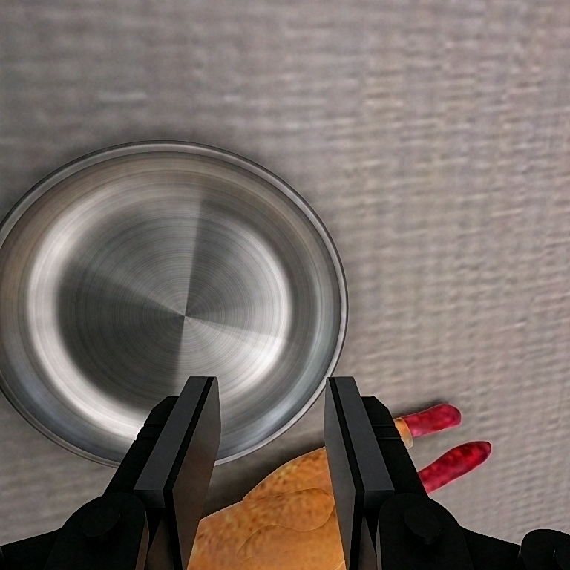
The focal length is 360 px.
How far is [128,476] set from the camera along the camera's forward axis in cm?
6.7

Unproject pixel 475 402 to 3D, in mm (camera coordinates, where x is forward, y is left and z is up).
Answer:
(207, -111, -69)

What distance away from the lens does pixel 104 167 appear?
0.12 meters

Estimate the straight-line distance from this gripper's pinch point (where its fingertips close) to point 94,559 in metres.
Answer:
0.05

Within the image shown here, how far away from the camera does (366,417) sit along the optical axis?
0.252ft

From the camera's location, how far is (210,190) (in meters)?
0.14

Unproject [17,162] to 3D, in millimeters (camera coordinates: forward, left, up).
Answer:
(127, 96, 44)

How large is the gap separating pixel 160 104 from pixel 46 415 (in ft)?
0.42

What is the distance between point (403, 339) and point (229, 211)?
0.11m

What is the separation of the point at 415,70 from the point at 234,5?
0.249 ft

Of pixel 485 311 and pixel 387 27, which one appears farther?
pixel 485 311

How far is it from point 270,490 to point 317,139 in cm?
16.1

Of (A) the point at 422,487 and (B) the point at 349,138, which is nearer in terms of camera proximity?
(A) the point at 422,487

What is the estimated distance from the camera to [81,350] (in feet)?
0.49

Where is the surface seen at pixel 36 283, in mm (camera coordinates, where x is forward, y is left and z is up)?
(134, 94, 0)

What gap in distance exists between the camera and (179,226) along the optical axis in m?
0.14

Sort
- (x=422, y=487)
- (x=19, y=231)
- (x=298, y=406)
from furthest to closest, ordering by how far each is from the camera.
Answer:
(x=298, y=406) → (x=19, y=231) → (x=422, y=487)

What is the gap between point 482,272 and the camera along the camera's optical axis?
0.599 feet

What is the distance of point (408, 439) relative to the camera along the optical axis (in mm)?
184

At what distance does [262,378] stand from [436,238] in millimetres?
107

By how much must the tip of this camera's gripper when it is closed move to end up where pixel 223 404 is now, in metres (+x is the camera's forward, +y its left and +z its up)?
(0.077, 0.026, -0.022)

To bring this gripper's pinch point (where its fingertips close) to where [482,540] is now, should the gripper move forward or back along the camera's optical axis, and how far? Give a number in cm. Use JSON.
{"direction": "back", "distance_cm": 3.6}

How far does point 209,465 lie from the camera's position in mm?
87

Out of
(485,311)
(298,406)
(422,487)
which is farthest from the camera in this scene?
(485,311)

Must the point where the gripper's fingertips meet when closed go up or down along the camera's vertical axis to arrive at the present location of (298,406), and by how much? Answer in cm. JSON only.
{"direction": "down", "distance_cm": 2.1}

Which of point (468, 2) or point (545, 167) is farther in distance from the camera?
point (545, 167)

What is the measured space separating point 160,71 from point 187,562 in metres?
0.15
